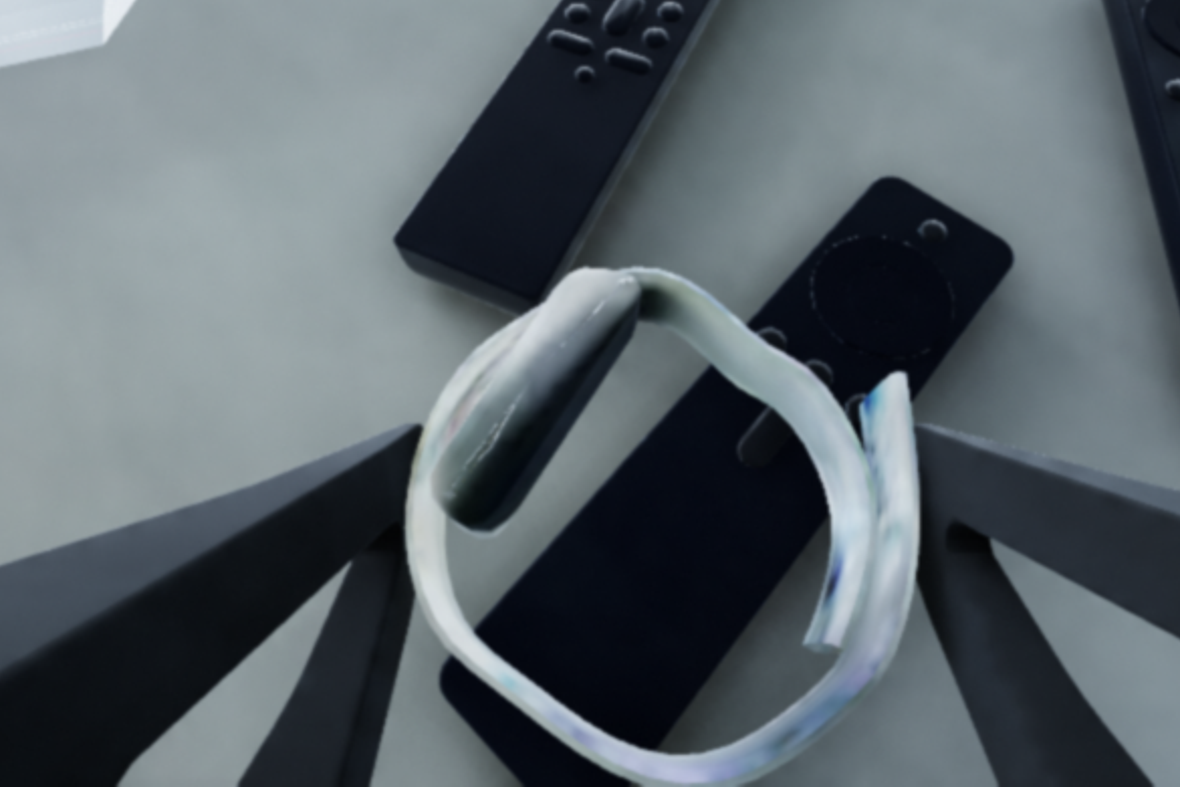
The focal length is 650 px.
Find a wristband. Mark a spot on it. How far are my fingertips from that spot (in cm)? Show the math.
Where the fingertips would meet: at (662, 462), depth ≈ 9.5 cm
Wristband: at (485, 459), depth ≈ 8.6 cm
Ahead = object depth − fingertip depth = 8.6 − 9.5 = -0.9 cm
Right of the fingertips ≈ -2.4 cm
Down from the fingertips ≈ -0.2 cm
Total distance = √(ahead² + right² + down²) = √((-0.9)² + (-2.4)² + (-0.2)²) = 2.6 cm
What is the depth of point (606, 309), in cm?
9.5
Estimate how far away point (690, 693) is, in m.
0.11
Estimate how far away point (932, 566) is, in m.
0.09
